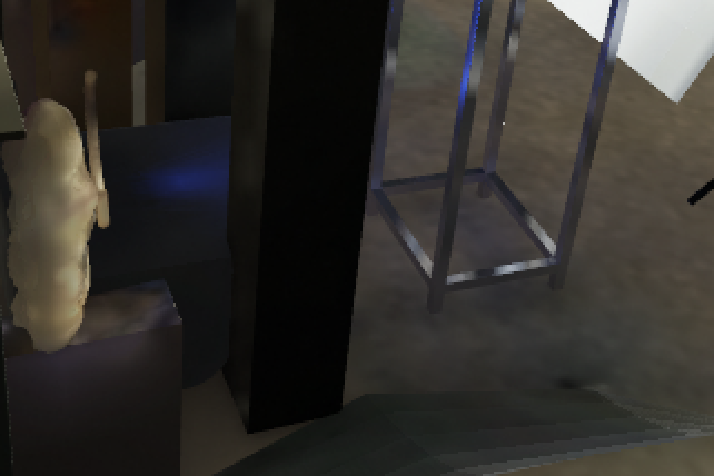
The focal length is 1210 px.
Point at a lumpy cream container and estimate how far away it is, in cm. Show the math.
Location: (65, 187)
Endpoints: (9, 215), (108, 210)
Apparent size = √((108 − 9)² + (215 − 210)²) = 99 px
Physical size ≈ 10.1 cm
Distance from the camera = focal length × physical size ÷ apparent size = 1210 × 10.1 ÷ 99 = 123.4 cm
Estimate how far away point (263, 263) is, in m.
1.538
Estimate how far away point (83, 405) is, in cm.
141.2
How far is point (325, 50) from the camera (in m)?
1.403
